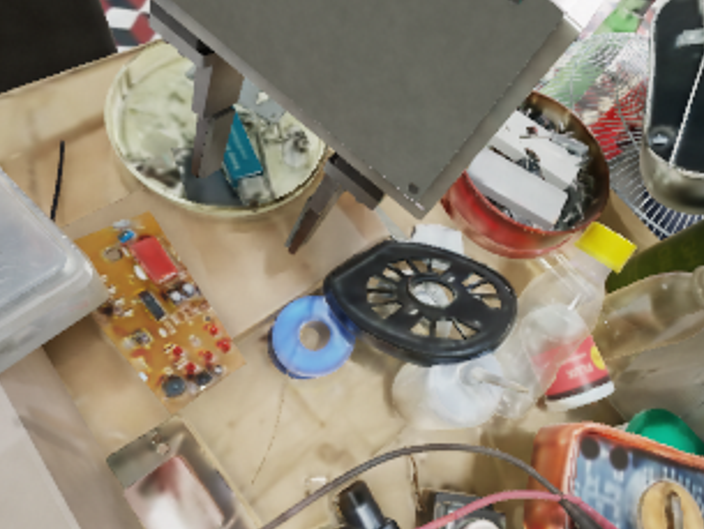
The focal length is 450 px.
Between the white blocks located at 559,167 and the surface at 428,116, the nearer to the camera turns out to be the surface at 428,116.
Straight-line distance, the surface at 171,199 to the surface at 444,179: 8.1 inches.
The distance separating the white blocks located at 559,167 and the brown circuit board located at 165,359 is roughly 13.4 inches.
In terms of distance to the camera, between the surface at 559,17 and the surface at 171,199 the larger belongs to the surface at 171,199.
